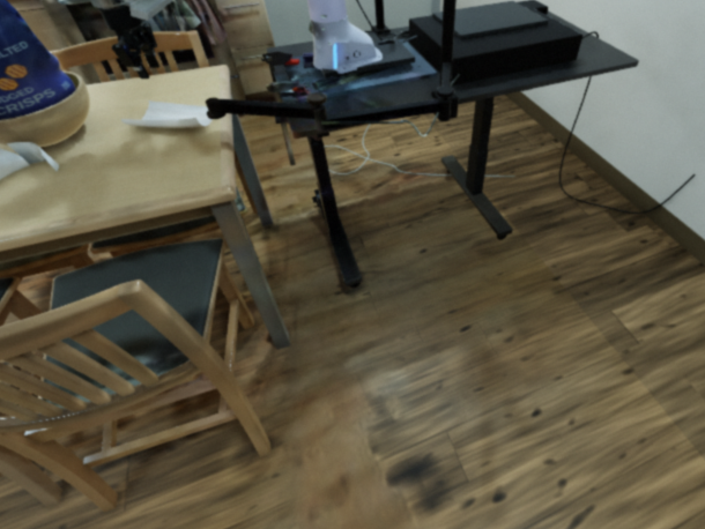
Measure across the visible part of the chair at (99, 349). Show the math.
Physical size ≈ 54.6 cm
Endpoints: (71, 270), (136, 452)
Size in pixels = √((136 − 71)² + (452 − 270)²) = 193 px
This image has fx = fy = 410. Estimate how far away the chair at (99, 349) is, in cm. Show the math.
Depth = focal length × physical size ÷ size in pixels = 410 × 54.6 ÷ 193 = 116.0 cm
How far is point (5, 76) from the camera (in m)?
0.932
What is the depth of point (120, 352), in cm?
76.8
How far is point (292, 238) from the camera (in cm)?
191.7
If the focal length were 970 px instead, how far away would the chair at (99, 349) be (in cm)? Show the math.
Depth = focal length × physical size ÷ size in pixels = 970 × 54.6 ÷ 193 = 274.4 cm
